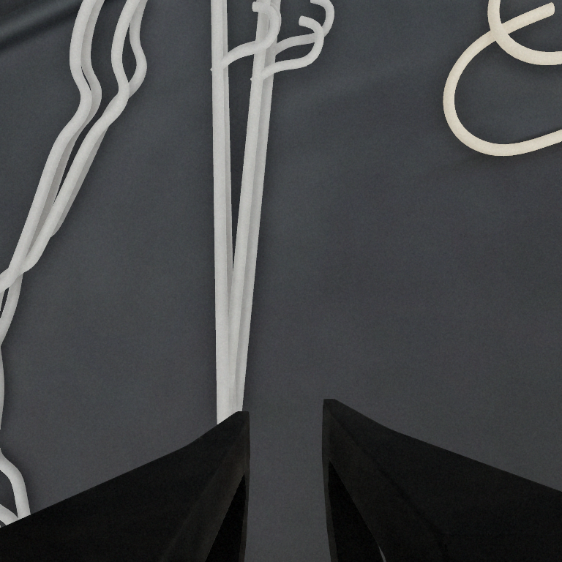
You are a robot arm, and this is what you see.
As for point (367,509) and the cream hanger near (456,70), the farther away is the cream hanger near (456,70).
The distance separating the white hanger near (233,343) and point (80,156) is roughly 11.4 cm.
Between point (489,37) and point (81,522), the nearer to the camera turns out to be point (81,522).
